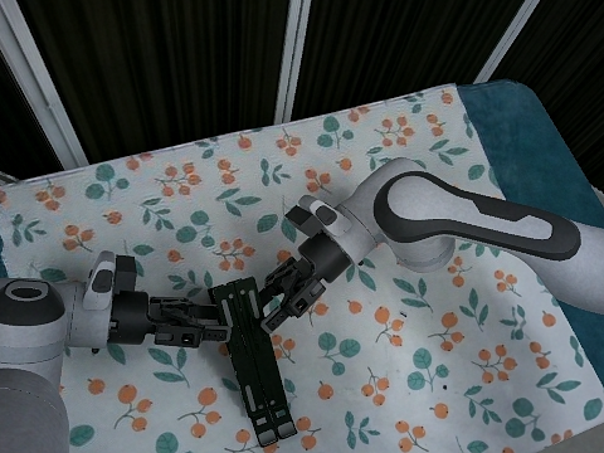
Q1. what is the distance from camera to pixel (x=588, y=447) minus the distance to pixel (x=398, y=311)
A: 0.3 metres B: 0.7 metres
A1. B: 0.7 metres

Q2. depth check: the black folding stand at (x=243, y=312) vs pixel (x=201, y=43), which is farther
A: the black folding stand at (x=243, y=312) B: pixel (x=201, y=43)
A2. B: pixel (x=201, y=43)

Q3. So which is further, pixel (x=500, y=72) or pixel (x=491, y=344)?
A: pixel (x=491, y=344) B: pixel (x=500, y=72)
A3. B: pixel (x=500, y=72)

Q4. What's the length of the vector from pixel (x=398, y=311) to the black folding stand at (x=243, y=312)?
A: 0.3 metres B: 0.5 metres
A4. A: 0.3 metres

